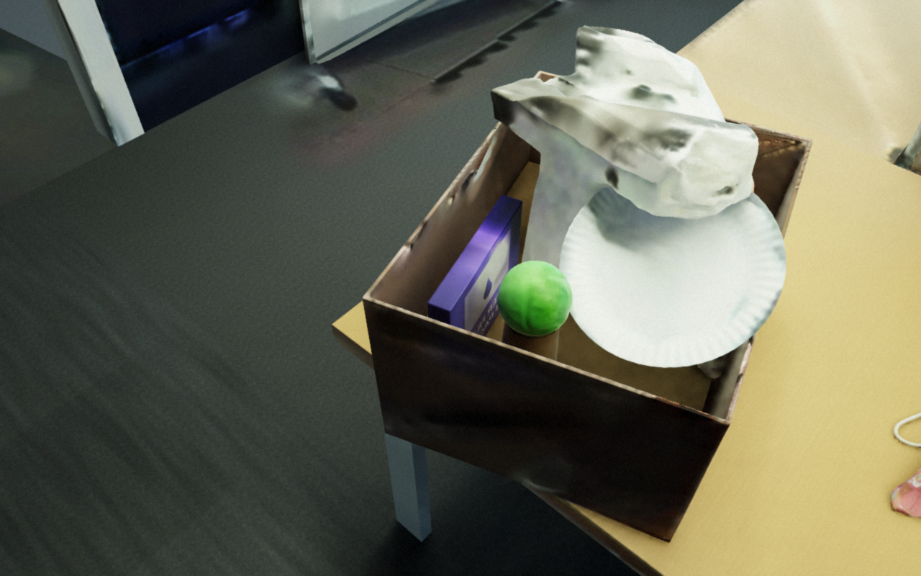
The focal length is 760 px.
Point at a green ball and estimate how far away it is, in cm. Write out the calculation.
Position in the image: (532, 307)
Opposite edges: (508, 272), (561, 325)
Size in the image = sqrt((561 - 508)^2 + (325 - 272)^2) = 75 px
True size ≈ 7.7 cm
Distance from the camera = focal length * true size / size in the image = 760 * 7.7 / 75 = 78.0 cm
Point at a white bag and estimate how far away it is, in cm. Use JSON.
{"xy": [676, 132], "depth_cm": 73.1}
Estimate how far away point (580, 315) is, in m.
0.804
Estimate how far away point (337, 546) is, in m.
1.637
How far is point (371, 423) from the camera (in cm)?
184.5
